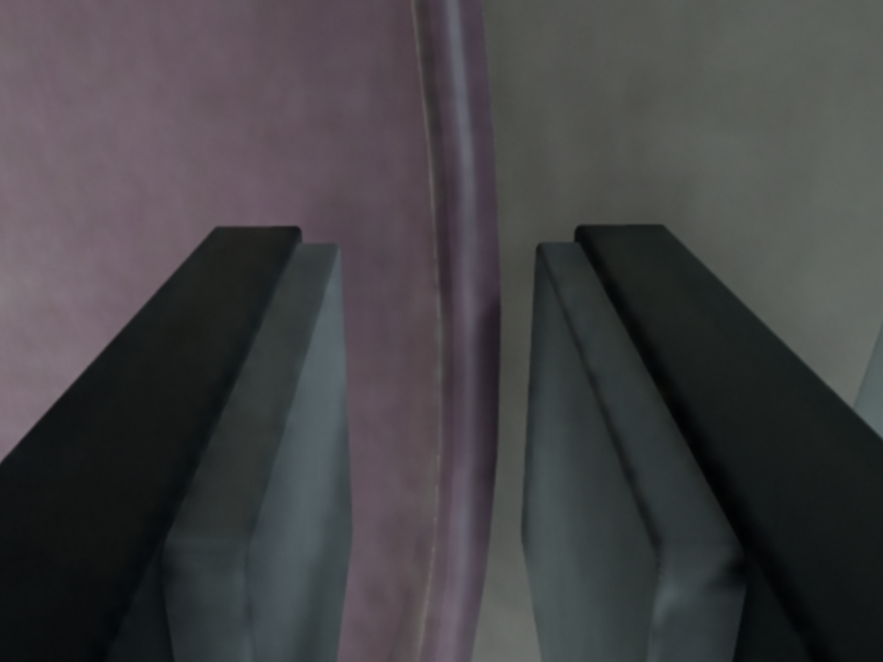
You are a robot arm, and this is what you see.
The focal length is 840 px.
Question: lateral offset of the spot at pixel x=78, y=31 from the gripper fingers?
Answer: Left by 4.6 centimeters

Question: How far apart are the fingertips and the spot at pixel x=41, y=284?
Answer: ~9.8 centimeters

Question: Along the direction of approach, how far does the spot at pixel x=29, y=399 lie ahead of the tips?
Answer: ~8.0 centimeters

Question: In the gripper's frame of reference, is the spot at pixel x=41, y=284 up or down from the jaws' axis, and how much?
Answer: Down by 1.8 centimeters

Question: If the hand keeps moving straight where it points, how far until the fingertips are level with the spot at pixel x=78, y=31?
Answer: ~5.5 centimeters

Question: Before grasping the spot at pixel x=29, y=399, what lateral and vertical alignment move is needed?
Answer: Left by 7.6 centimeters, then down by 4.5 centimeters

